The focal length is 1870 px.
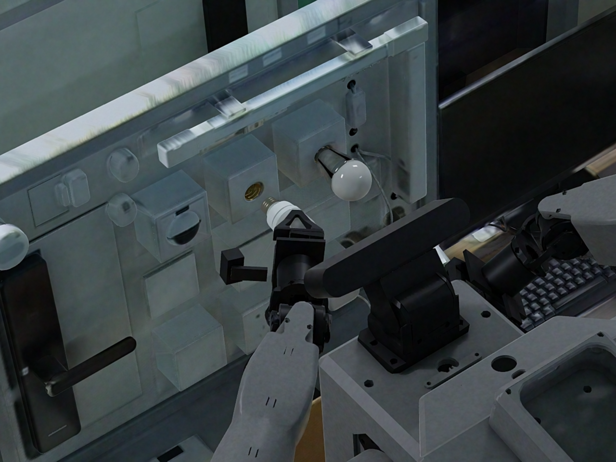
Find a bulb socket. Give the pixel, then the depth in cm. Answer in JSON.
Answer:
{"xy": [245, 160], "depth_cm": 262.3}

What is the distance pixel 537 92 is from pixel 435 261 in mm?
1298

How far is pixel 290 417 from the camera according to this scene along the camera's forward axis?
7.539 feet

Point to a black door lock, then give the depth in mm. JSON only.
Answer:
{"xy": [24, 327], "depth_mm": 2561}

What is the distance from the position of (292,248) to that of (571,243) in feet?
1.217

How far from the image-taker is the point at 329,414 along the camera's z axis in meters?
1.880

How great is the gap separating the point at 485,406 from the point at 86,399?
119.2cm

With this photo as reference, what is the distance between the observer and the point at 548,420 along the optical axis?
5.425ft

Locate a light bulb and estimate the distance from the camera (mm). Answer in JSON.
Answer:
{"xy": [346, 167], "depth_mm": 2632}

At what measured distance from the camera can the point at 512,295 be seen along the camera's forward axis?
2447mm

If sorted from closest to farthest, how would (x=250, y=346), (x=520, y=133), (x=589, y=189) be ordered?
(x=589, y=189)
(x=250, y=346)
(x=520, y=133)

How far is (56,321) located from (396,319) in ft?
2.987

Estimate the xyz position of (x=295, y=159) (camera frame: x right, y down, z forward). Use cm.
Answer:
(-1.8, -10.2, 266.9)

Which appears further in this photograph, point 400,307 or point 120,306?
point 120,306

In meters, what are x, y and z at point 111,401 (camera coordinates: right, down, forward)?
(-0.294, 0.255, 2.801)

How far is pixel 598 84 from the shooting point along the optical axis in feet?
10.361

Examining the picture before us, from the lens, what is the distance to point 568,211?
2358mm

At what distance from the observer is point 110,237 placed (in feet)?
8.537

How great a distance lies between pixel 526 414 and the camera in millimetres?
1606

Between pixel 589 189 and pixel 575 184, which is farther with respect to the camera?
pixel 575 184
